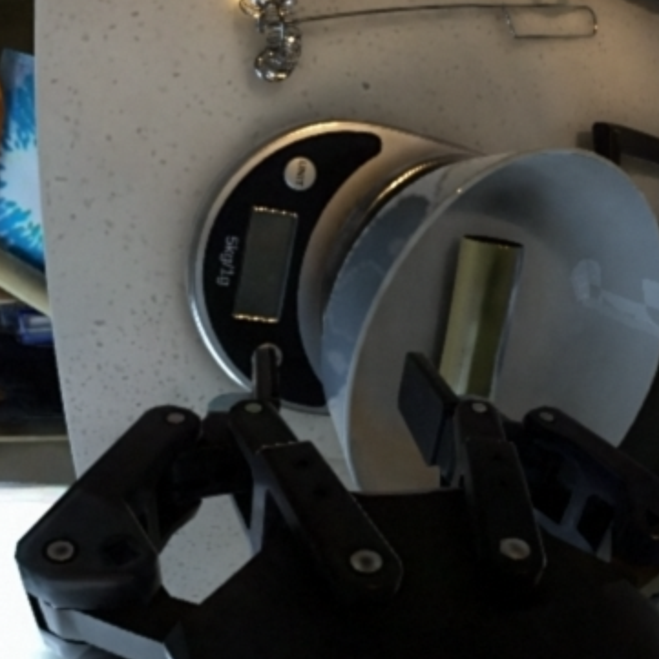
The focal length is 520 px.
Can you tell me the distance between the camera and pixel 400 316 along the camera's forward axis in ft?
0.805

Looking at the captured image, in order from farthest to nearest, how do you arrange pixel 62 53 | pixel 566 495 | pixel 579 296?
pixel 579 296
pixel 62 53
pixel 566 495

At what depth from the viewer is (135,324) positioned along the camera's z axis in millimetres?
248

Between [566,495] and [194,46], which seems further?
[194,46]

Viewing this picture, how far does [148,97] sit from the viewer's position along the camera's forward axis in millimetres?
213

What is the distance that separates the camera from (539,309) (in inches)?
10.82

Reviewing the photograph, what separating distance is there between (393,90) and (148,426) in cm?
21.8

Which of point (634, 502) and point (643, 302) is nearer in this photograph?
point (634, 502)

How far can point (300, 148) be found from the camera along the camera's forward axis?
22.4 cm

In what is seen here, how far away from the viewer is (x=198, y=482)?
116mm

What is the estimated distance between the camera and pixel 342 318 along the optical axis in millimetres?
189

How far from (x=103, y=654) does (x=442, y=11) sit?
308 millimetres

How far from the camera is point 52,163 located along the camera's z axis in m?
0.208

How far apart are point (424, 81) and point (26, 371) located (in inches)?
32.91

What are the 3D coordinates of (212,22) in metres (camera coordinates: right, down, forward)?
(-0.051, -0.146, 0.211)

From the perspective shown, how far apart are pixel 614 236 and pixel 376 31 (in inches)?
6.23

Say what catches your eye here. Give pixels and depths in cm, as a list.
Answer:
- shiny metal cylinder (460, 367): 23.6 cm
- rolling pin (22, 287): 73.3 cm

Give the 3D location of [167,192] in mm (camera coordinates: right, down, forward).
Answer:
(-77, -66, 232)
